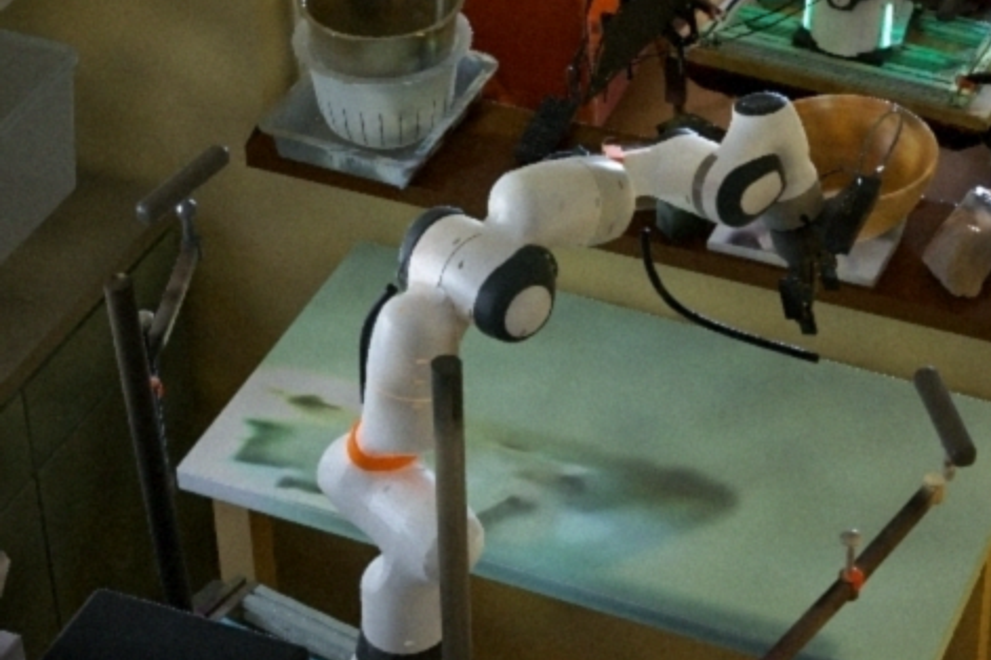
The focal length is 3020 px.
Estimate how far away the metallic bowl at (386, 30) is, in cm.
436.4
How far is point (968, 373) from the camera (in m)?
4.322
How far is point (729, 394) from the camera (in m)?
4.309
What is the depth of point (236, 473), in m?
4.161
